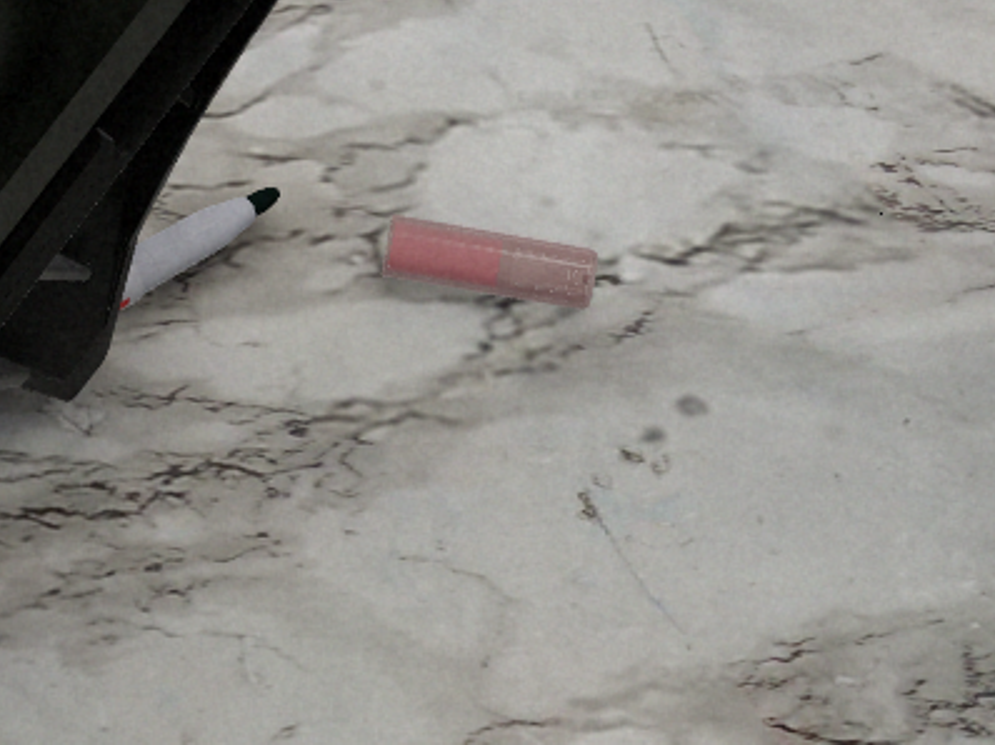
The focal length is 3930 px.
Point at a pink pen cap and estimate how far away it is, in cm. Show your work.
Position in the image: (573, 263)
Endpoints: (387, 243), (594, 278)
Span in the image = √((594 - 387)² + (278 - 243)²) = 210 px
Real span ≈ 4.1 cm
Depth = focal length × real span / span in the image = 3930 × 4.1 / 210 = 76.7 cm
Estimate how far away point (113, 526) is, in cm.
72.3
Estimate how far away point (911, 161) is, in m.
0.822
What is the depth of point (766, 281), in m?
0.790
